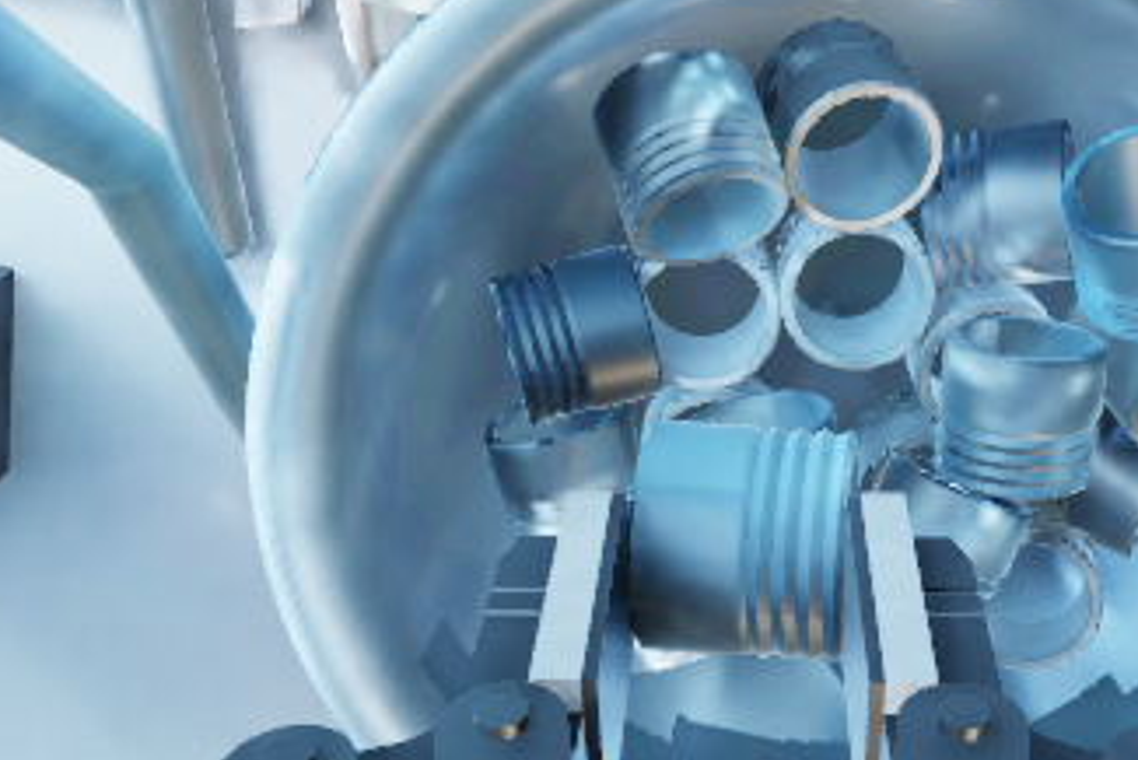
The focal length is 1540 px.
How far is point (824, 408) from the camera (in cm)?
27.2
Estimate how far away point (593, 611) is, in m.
0.156
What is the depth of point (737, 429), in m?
0.186
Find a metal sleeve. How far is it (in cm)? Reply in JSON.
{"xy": [723, 499], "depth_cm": 17.7}
